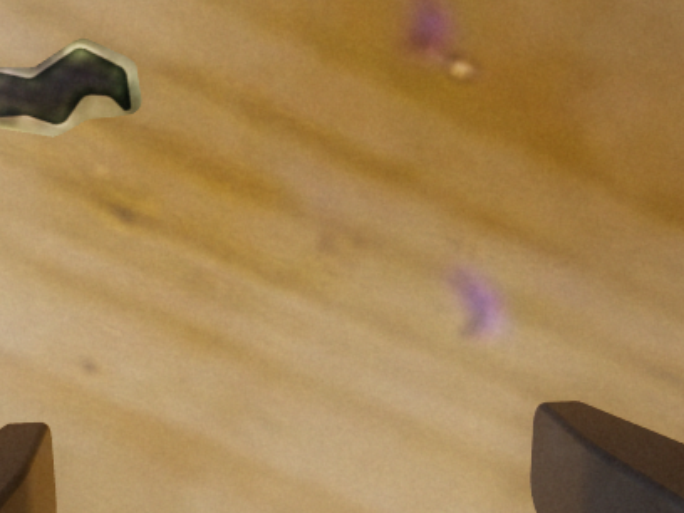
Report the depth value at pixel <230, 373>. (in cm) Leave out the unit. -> 15.5
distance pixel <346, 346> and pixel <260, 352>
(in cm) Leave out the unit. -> 1.2
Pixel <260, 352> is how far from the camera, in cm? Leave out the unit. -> 15.4
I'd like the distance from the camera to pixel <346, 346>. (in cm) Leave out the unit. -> 15.4
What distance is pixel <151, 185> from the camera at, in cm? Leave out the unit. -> 14.7
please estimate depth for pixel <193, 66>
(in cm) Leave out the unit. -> 14.2
